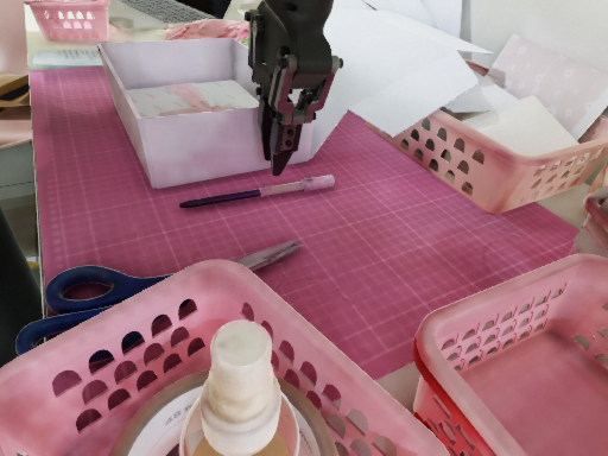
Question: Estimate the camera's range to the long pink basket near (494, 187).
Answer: around 37.1 cm

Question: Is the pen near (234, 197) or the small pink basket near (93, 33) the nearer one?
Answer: the pen

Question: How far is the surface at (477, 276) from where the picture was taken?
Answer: around 32.2 cm

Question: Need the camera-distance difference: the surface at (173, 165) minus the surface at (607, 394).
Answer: around 11.8 cm

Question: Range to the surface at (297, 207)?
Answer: around 37.1 cm

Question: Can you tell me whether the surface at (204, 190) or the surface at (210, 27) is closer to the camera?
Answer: the surface at (204, 190)

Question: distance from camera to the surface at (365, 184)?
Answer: around 41.3 cm

